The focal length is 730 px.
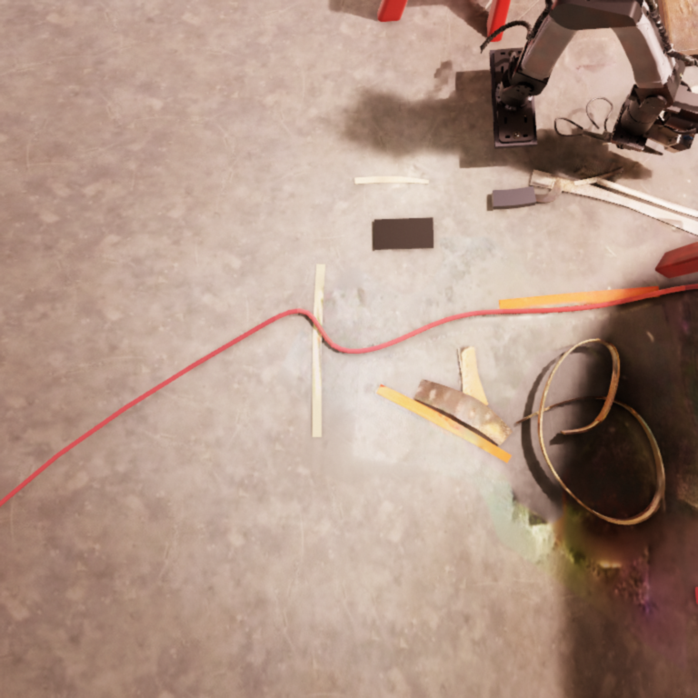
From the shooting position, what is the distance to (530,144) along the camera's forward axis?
1.483 m

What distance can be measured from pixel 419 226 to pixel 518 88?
34.6cm

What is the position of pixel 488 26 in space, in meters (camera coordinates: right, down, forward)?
(0.310, -0.715, 1.627)

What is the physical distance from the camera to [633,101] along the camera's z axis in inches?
52.82

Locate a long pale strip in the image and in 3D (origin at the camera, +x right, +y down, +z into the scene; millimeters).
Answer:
[654, 214], at (646, -283, 1547)

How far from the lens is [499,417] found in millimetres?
1514

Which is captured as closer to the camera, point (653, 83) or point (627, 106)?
point (653, 83)

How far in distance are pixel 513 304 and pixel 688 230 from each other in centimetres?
39.6

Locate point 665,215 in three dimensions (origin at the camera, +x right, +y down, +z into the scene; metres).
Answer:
(0.668, -0.281, 1.545)

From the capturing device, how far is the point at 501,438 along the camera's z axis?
1510mm

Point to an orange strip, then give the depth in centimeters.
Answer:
(382, 388), 154.9 centimeters

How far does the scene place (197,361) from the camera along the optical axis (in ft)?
5.190

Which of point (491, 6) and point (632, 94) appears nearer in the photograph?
point (632, 94)

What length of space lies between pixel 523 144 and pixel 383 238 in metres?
0.347

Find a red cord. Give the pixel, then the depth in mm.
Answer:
(451, 319), 1549 mm

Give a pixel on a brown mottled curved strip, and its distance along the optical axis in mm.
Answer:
[444, 396], 1527 mm

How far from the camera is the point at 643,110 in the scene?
1.299 metres

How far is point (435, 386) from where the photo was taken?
5.033 feet

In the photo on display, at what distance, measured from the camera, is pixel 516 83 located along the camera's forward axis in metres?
1.381

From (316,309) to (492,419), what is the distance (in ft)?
1.436

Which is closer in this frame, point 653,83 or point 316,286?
point 653,83
